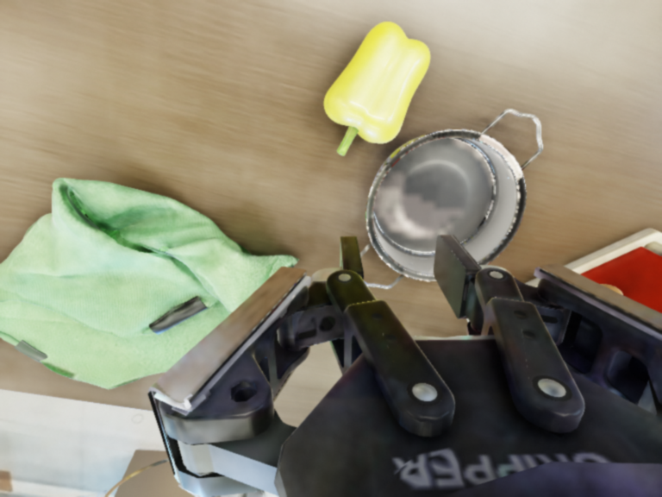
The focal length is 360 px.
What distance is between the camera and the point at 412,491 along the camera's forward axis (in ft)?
0.200

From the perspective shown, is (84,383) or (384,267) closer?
(384,267)

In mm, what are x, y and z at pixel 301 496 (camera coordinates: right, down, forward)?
(-5, 42, 62)

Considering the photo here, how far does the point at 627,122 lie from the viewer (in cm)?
23.7

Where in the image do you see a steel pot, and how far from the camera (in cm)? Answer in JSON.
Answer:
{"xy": [429, 185], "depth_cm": 25.1}

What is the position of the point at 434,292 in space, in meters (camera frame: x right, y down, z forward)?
(0.081, 0.034, 0.288)

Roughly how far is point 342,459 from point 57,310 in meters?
0.298

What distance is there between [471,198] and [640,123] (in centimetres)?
11.4

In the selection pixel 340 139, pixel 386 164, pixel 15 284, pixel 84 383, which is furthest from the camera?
pixel 84 383

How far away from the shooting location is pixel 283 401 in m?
0.335

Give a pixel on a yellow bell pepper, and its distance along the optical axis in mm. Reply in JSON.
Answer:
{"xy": [378, 116], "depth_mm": 189}

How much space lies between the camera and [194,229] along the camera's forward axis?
9.88 inches

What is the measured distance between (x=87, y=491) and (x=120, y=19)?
192.3 centimetres

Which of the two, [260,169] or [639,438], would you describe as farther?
[260,169]

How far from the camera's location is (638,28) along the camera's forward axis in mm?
214

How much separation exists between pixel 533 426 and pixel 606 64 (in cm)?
24.6

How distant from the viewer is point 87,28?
0.210 m

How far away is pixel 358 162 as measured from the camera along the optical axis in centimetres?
24.5

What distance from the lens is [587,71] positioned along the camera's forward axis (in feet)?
0.733
